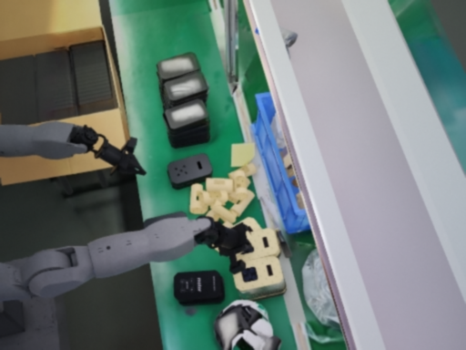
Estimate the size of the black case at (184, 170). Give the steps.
Real size ≈ 15.0 cm
Edges: (169, 175), (211, 163)
Size in pixels = √((211 − 169)² + (175 − 163)²) = 44 px
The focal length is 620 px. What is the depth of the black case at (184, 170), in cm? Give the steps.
Depth = focal length × real size ÷ size in pixels = 620 × 15.0 ÷ 44 = 211.4 cm
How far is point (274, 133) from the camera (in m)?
2.194
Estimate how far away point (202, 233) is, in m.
1.700
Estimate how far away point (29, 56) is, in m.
2.401
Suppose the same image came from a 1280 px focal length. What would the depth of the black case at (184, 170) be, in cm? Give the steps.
Depth = focal length × real size ÷ size in pixels = 1280 × 15.0 ÷ 44 = 436.4 cm
